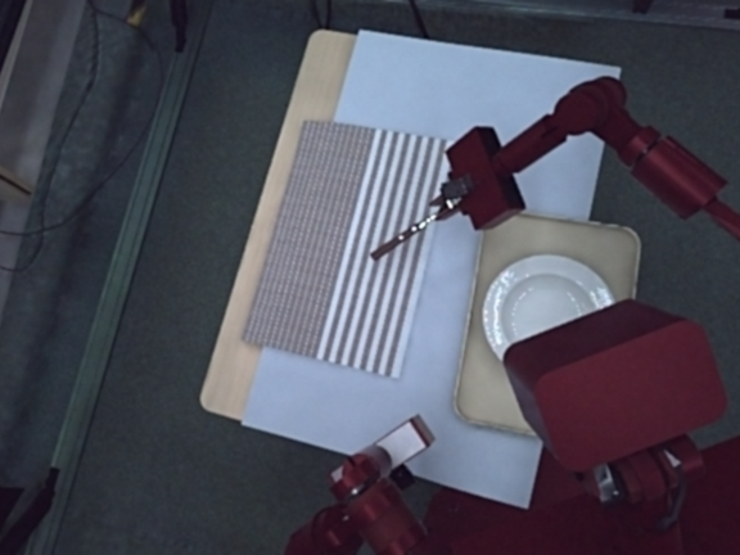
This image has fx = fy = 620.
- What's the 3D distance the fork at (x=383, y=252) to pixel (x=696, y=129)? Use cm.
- 122.6 centimetres.
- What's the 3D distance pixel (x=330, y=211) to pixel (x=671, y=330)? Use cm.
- 83.7 centimetres.
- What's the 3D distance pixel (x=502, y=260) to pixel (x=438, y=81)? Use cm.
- 37.3 centimetres.
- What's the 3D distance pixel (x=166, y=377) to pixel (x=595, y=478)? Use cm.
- 157.7 centimetres.
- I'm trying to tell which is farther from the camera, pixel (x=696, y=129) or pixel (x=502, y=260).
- Pixel (x=696, y=129).
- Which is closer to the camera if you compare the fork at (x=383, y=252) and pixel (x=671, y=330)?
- Pixel (x=671, y=330).
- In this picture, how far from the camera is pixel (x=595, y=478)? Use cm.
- 40.8 centimetres.
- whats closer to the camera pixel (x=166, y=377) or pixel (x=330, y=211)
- Pixel (x=330, y=211).
